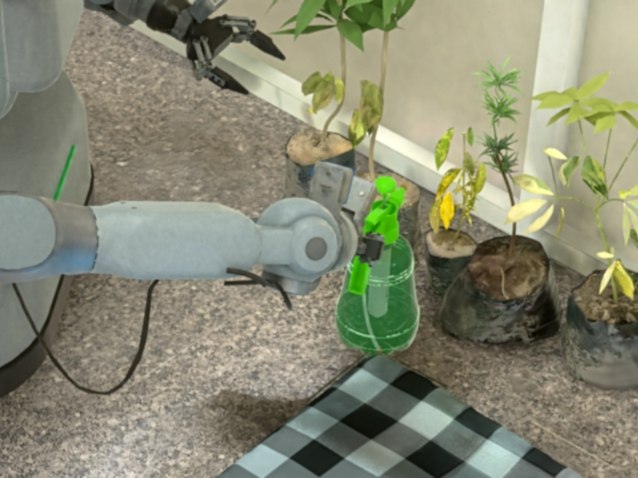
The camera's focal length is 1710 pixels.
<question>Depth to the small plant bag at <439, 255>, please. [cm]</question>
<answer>~238cm</answer>
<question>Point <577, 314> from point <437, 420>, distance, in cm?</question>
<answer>~25cm</answer>
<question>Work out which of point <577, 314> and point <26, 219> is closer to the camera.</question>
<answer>point <26, 219></answer>
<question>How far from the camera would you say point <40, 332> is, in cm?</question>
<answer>~220cm</answer>
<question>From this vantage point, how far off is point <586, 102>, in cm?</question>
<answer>~218cm</answer>
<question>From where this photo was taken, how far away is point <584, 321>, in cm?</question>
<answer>~225cm</answer>
